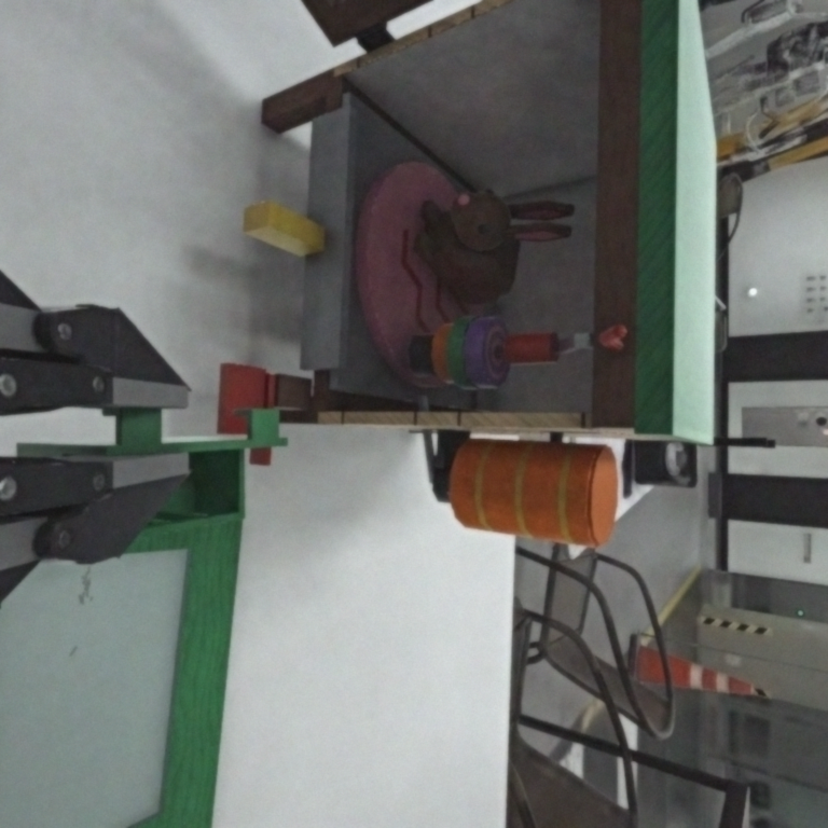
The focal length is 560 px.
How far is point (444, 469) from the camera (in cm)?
28.9
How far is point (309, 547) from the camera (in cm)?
35.3
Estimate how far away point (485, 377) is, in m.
0.271
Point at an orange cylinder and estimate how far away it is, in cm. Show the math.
Position in the image: (480, 498)
Endpoints: (449, 486), (617, 497)
Apparent size = √((617 − 449)² + (497 − 486)²) = 168 px
Physical size ≈ 7.9 cm
Depth = focal length × physical size / apparent size = 560 × 7.9 / 168 = 26.3 cm
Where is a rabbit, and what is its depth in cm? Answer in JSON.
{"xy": [458, 238], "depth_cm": 31.1}
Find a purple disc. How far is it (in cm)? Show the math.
Position in the image: (484, 341)
Endpoints: (486, 316), (486, 387)
Apparent size = 387 − 316 = 71 px
Physical size ≈ 3.5 cm
Depth = focal length × physical size / apparent size = 560 × 3.5 / 71 = 27.6 cm
